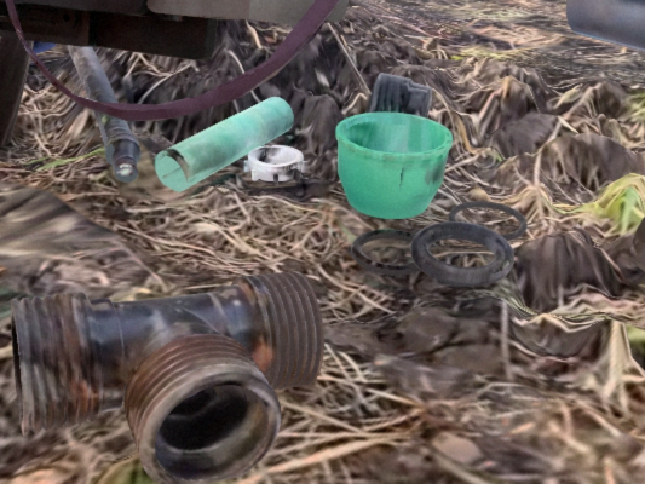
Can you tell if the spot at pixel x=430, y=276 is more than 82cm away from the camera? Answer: No.
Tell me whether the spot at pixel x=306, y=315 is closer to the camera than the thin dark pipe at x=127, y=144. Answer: Yes.
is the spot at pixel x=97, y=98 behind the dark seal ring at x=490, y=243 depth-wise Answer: Yes.
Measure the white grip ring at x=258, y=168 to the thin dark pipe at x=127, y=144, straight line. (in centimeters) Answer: 7.9
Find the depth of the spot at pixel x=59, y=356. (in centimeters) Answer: 22.2
